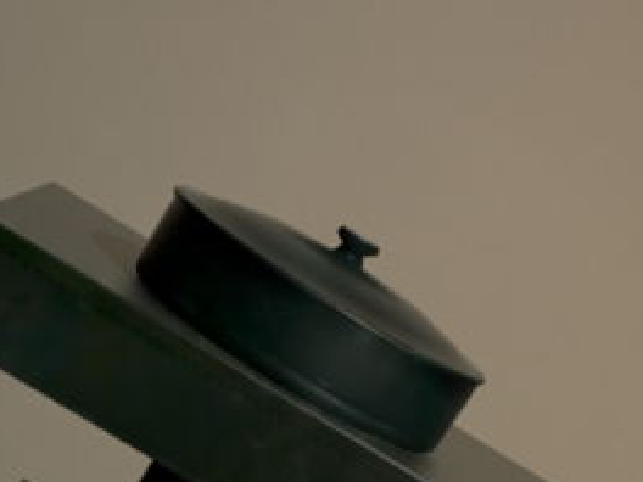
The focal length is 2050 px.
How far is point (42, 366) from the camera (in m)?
1.454
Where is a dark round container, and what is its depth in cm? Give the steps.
Location: (217, 276)
Opposite edges: (163, 212), (467, 402)
Span in pixels = √((467 − 163)² + (402 − 212)²) = 358 px
Actual span ≈ 27.0 cm
Depth = focal length × actual span ÷ span in pixels = 2050 × 27.0 ÷ 358 = 154.6 cm
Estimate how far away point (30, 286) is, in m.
1.443
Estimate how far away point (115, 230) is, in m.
1.800
